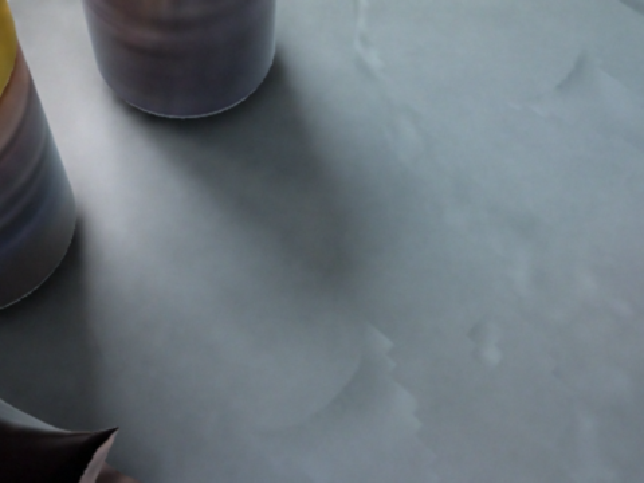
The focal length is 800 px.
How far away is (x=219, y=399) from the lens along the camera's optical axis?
0.707ft

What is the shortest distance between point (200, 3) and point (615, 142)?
14.3cm

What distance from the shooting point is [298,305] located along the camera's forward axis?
231 millimetres

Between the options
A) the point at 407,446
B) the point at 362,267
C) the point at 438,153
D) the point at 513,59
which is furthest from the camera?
the point at 513,59

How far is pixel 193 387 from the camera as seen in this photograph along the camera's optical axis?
217mm

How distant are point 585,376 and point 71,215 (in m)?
0.15

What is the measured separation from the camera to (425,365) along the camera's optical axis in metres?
0.23

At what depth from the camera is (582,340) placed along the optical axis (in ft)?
0.76

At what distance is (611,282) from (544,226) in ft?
0.08

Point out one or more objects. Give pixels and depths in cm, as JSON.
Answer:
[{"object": "yellow lidded jar", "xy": [4, 169], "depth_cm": 17.9}]

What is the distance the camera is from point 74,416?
210 mm

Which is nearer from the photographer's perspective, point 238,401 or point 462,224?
point 238,401

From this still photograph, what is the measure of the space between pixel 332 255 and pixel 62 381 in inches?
3.31

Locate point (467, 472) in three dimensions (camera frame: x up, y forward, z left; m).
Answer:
(-0.061, 0.212, -0.038)

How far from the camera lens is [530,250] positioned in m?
0.25

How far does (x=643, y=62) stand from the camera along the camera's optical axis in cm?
28.5

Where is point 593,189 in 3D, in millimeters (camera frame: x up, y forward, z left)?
(16, 258, -86)
